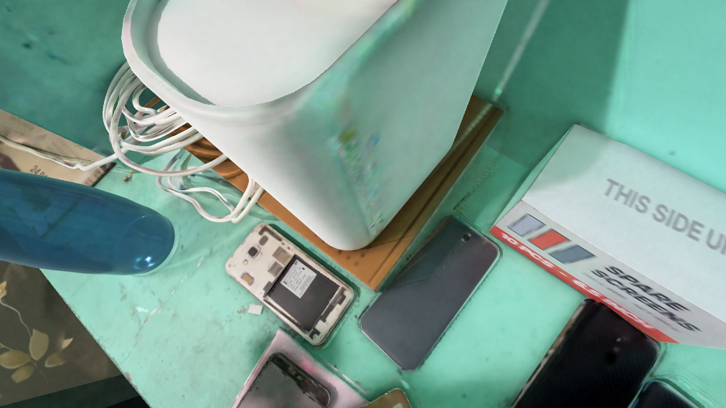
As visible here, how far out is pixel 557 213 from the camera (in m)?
0.243

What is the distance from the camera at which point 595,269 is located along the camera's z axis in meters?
0.260

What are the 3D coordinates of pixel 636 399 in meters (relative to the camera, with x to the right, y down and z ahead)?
(0.257, 0.183, 0.278)

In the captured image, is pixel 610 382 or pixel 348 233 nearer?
pixel 348 233

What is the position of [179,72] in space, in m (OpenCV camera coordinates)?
(-0.053, -0.038, 0.087)

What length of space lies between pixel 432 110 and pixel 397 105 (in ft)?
0.164

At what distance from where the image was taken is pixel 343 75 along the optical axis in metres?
0.077

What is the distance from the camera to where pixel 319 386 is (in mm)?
300

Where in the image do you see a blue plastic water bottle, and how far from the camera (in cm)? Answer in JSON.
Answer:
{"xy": [103, 244], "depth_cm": 28.2}

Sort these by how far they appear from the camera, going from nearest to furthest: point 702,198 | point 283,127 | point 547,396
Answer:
point 283,127 < point 702,198 < point 547,396

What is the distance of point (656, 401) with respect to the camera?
0.269m

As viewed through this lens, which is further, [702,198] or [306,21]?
[702,198]

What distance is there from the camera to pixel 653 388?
10.76 inches

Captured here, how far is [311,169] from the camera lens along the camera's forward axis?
105 mm

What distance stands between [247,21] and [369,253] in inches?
8.19

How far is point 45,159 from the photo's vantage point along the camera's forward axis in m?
0.431

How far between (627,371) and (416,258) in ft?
0.724

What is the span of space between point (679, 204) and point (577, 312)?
0.441 feet

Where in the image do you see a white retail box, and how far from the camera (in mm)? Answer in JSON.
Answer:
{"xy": [684, 329], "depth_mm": 247}
